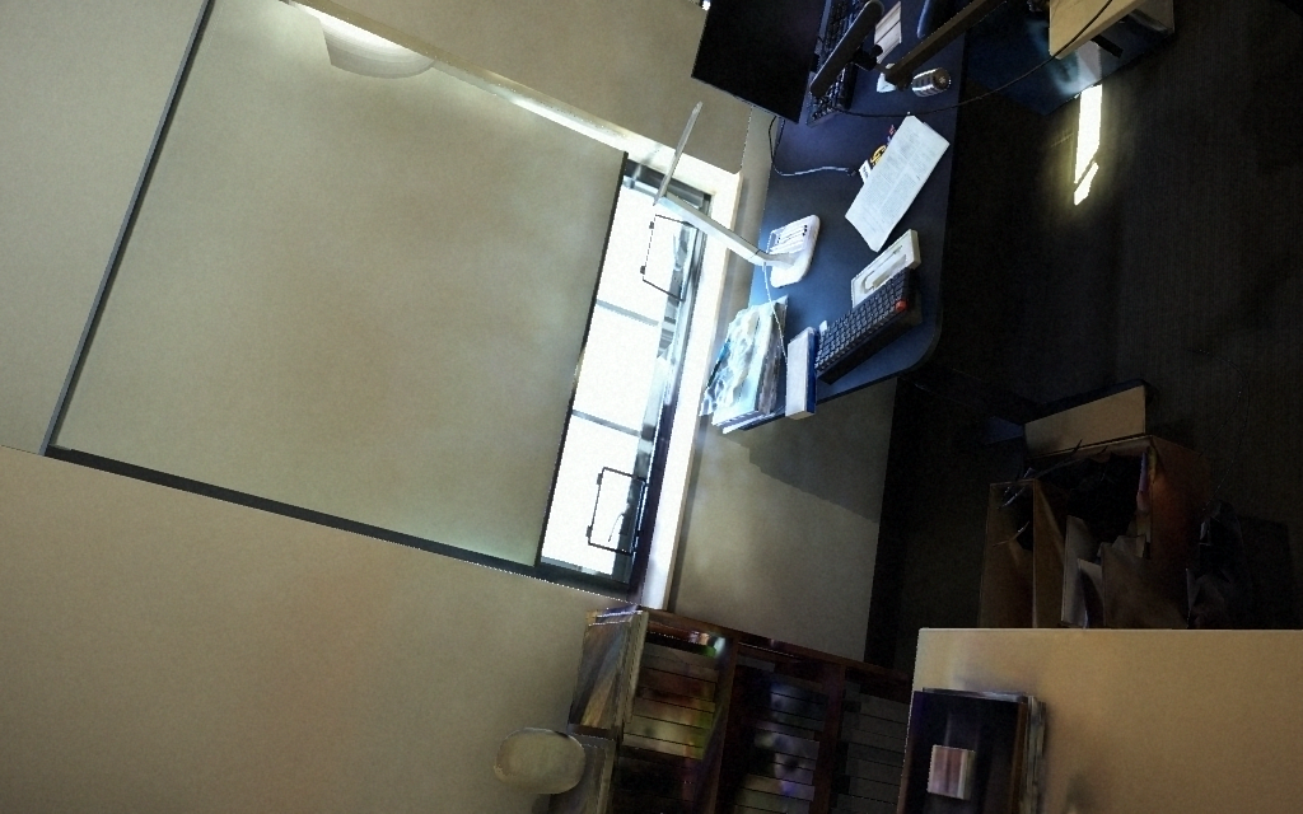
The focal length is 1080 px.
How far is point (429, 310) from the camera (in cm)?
273.1
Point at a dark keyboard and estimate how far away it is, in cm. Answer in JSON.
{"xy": [844, 349], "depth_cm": 234.9}
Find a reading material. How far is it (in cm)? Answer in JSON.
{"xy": [753, 415], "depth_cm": 267.7}
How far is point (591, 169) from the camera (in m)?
3.02
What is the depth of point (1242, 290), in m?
2.41
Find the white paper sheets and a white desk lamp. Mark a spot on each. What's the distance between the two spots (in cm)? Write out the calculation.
White paper sheets: pixel (877, 195), depth ≈ 250.9 cm
White desk lamp: pixel (795, 261), depth ≈ 275.6 cm
Gap in the image plane ≈ 19.7 cm
Depth gap = 275.6 − 250.9 = 24.7 cm
Straight-line distance = √(gap in the image plane² + depth gap²) = √(19.7² + 24.7²) = 31.6 cm
